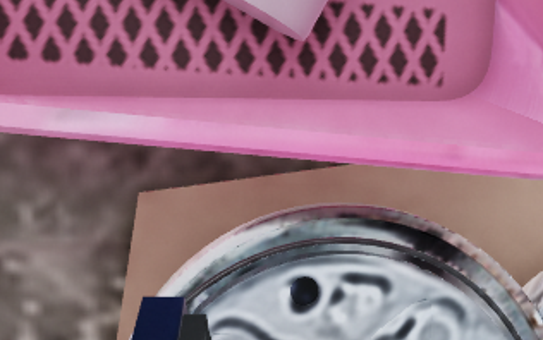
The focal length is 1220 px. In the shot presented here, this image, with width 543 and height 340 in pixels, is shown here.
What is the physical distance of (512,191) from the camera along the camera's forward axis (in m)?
0.420

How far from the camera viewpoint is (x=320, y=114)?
37.2 cm

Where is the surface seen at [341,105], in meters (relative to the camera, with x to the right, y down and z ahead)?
(0.023, -0.021, 0.398)

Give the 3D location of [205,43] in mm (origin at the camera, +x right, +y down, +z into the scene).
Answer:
(-22, -42, 411)

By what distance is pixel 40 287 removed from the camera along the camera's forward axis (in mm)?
414

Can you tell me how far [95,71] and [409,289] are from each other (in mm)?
132

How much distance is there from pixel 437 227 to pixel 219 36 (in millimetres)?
105

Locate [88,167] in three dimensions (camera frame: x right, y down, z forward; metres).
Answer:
(-0.060, -0.001, 0.413)

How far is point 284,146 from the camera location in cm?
29.2

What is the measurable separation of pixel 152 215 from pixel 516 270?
0.127 m

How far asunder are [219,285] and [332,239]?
0.126 ft

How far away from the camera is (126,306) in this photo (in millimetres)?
412

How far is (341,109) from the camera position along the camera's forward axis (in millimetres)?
388

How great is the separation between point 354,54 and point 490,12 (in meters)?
0.049

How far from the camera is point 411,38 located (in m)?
0.417

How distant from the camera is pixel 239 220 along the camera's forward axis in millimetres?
414

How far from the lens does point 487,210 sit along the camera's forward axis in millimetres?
420
